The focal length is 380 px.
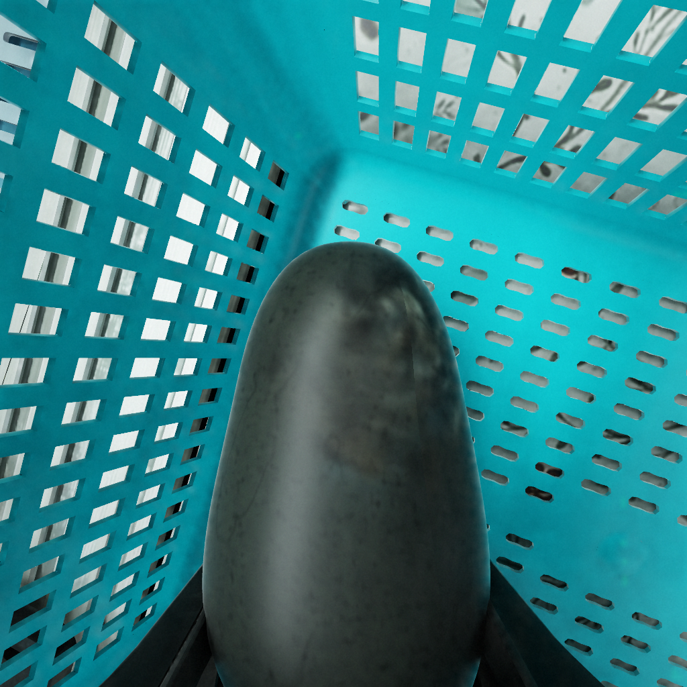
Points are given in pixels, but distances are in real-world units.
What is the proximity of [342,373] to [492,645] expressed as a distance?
52mm

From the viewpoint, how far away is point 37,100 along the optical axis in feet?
0.200

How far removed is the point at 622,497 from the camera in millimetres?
124

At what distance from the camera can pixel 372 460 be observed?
61mm

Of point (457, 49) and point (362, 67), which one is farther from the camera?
point (457, 49)

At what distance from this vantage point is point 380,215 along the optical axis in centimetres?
13.1

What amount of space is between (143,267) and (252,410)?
0.155ft

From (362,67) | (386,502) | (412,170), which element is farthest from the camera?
(412,170)

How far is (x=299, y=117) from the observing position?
0.111 m

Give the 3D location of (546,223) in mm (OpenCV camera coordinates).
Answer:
(65, -39, 122)

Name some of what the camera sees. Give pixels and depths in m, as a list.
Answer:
- dark avocado (367, 490): 0.060 m
- turquoise plastic basket (294, 126): 0.112 m

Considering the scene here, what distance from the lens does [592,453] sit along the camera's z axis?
125mm

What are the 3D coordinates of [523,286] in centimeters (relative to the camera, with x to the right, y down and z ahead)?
(6.1, -1.9, 12.9)

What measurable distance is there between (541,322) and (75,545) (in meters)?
0.152

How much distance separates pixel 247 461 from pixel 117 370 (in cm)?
4.8

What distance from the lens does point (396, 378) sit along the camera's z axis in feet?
0.212

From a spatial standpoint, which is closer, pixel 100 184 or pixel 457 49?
pixel 100 184

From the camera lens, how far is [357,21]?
13.2 centimetres
